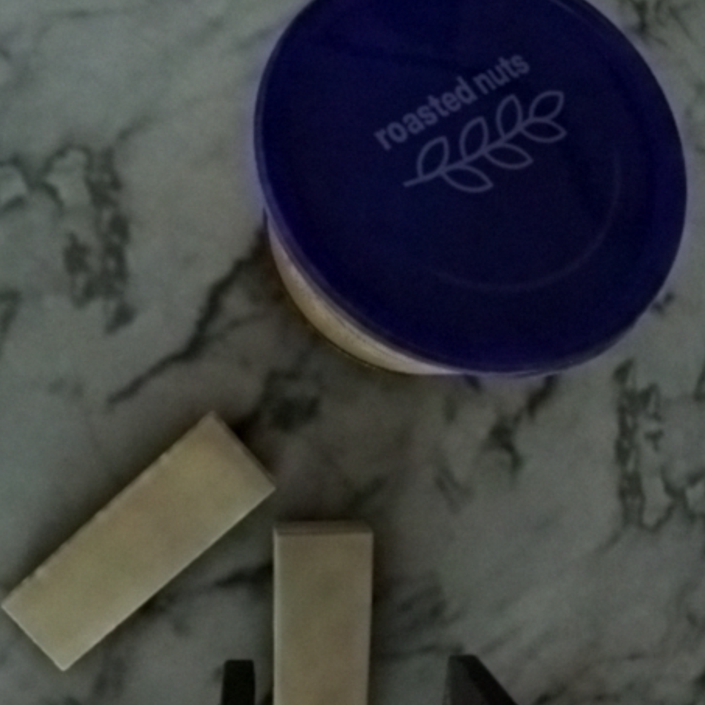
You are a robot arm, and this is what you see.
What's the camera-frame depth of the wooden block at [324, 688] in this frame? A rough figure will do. Roughly 17 cm
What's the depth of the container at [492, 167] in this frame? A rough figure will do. Roughly 13 cm
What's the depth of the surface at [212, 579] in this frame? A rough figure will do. Roughly 19 cm
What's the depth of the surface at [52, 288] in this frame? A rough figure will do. Roughly 18 cm
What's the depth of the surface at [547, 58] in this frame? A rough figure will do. Roughly 14 cm
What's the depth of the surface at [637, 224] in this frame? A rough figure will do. Roughly 14 cm
